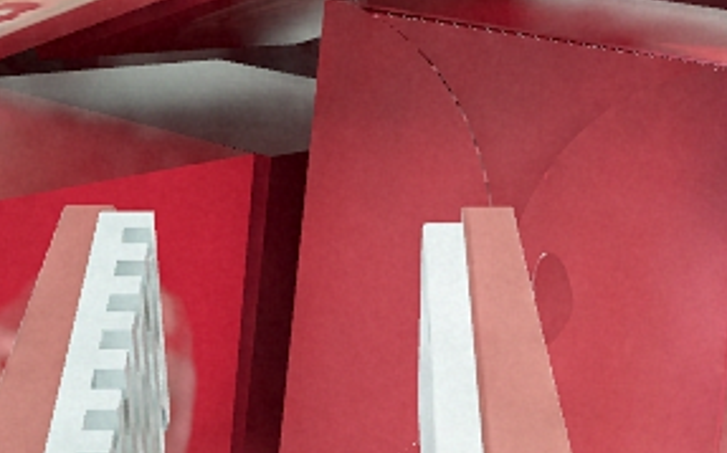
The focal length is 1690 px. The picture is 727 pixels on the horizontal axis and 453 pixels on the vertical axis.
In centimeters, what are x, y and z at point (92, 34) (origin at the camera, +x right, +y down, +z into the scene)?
(-5.3, -3.7, 32.6)

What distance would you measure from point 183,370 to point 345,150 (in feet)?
0.159

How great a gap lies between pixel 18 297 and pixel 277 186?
6.3 centimetres

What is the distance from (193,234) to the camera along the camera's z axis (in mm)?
293

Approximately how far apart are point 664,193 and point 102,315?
0.519 feet

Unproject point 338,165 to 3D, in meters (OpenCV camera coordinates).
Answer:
(-0.004, -0.011, 0.295)

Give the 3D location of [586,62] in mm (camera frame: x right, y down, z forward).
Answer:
(35, -26, 265)

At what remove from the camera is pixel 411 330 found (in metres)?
0.290

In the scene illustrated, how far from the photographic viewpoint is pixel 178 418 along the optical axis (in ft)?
0.988

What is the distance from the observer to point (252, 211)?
310 millimetres

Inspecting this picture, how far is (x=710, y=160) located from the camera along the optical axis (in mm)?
256

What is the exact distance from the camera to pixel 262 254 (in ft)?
1.017

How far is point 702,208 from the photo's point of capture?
258 millimetres

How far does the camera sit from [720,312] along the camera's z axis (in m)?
0.259

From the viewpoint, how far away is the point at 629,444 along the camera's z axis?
27.0cm
